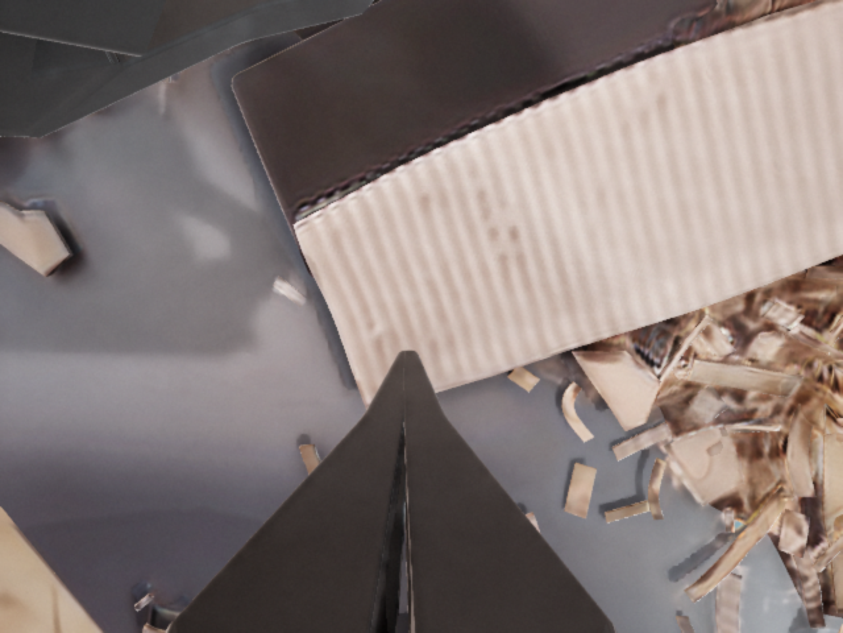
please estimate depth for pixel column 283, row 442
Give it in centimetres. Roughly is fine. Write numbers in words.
Sixteen centimetres.
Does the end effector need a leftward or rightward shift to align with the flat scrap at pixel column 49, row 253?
Left.
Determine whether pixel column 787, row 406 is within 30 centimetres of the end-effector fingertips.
Yes.
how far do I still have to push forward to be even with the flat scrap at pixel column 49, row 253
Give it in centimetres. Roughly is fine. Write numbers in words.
Five centimetres.
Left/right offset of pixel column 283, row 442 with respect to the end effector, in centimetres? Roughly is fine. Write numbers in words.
Left by five centimetres.
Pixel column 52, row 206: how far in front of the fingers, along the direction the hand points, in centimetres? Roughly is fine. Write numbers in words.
Seven centimetres.
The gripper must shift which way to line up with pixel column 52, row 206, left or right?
Left.
